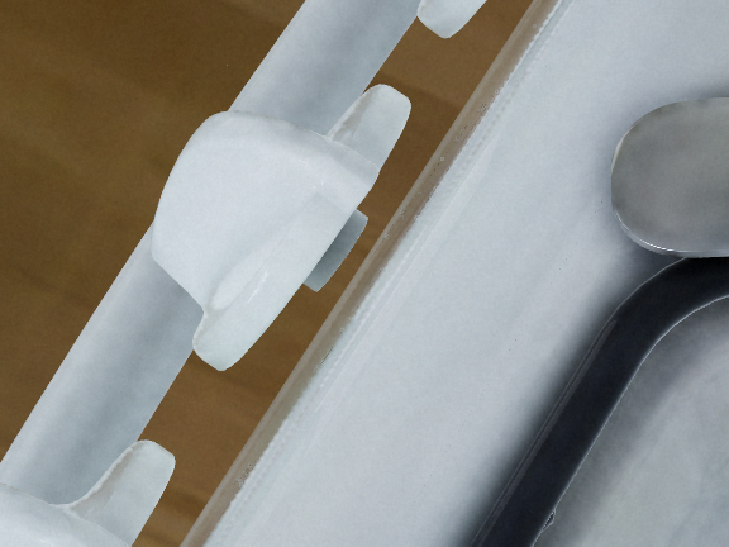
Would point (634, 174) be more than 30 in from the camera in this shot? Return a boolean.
false
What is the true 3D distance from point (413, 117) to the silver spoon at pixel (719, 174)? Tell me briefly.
The Euclidean distance from point (413, 117) to the silver spoon at pixel (719, 174) measures 44.0 in.
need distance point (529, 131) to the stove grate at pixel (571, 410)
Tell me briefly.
The distance from point (529, 131) to the stove grate at pixel (571, 410) is 1.8 in.
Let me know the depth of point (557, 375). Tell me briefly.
The estimated depth of point (557, 375) from the camera is 17.3 in.
